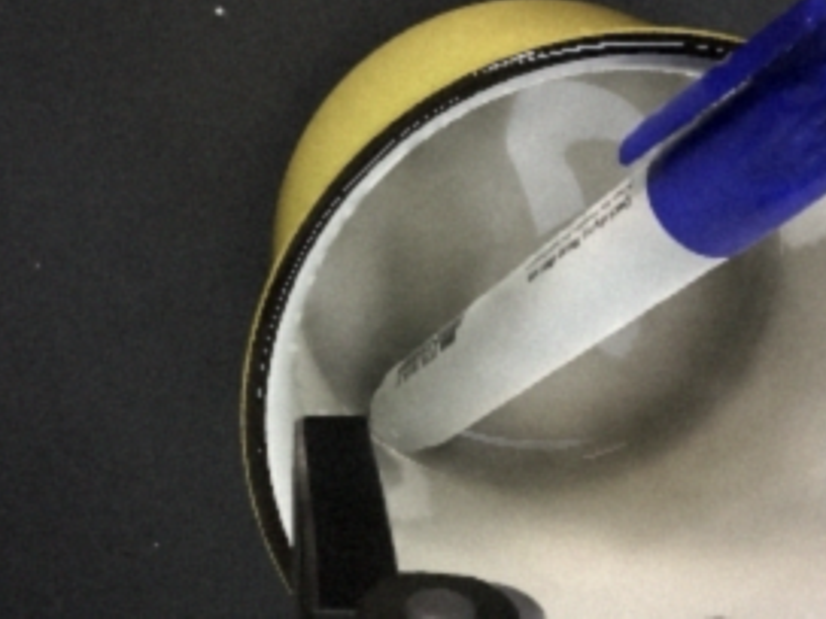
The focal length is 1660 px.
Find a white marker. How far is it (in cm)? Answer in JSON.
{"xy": [505, 356], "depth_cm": 23.8}
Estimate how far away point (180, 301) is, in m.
0.294
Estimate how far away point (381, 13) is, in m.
0.283
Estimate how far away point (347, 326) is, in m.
0.284
